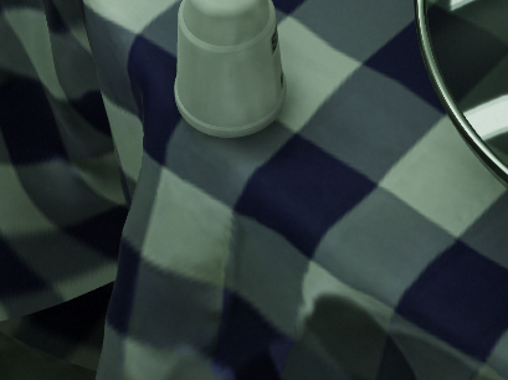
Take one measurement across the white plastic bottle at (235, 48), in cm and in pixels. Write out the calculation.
True span ≈ 4.0 cm
Edges: (177, 48), (279, 48)
Span in the image = 279 - 177 = 102 px
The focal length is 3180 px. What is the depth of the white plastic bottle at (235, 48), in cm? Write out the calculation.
Distance from the camera = focal length * true span / span in the image = 3180 * 4.0 / 102 = 124.7 cm
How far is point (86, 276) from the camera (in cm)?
160.4
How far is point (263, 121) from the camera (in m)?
1.264
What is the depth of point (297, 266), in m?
1.246
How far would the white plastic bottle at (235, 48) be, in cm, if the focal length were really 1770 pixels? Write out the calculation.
Distance from the camera = focal length * true span / span in the image = 1770 * 4.0 / 102 = 69.4 cm
